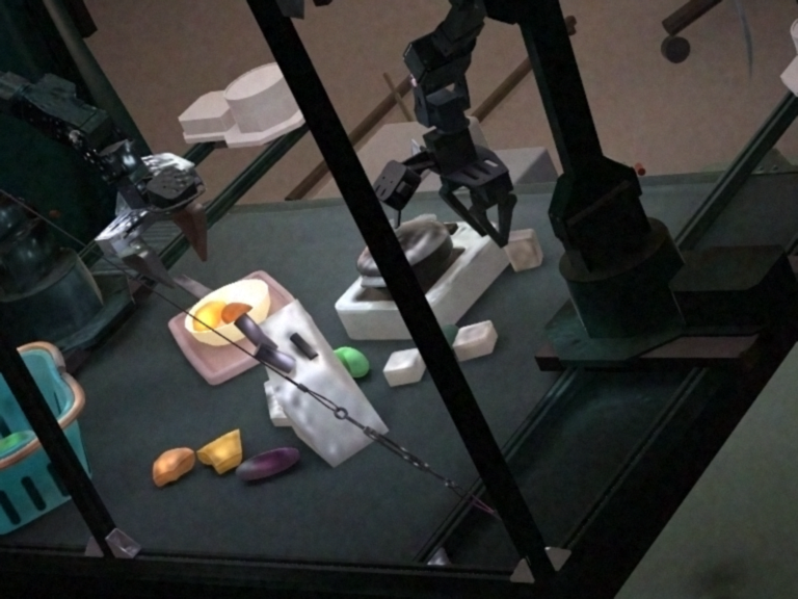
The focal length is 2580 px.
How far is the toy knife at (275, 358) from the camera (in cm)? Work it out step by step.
Actual size: about 4.6 cm
Edge pixels: (255, 348), (292, 367)
Apparent size = sqrt((292 - 255)^2 + (367 - 348)^2) = 42 px
Depth = focal length * actual size / apparent size = 2580 * 4.6 / 42 = 282.6 cm
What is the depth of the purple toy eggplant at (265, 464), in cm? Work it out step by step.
Actual size: about 7.6 cm
Edge pixels: (236, 474), (299, 453)
Apparent size = sqrt((299 - 236)^2 + (474 - 453)^2) = 66 px
Depth = focal length * actual size / apparent size = 2580 * 7.6 / 66 = 297.1 cm
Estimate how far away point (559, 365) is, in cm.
277.6
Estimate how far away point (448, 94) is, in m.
2.902
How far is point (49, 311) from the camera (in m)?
3.321
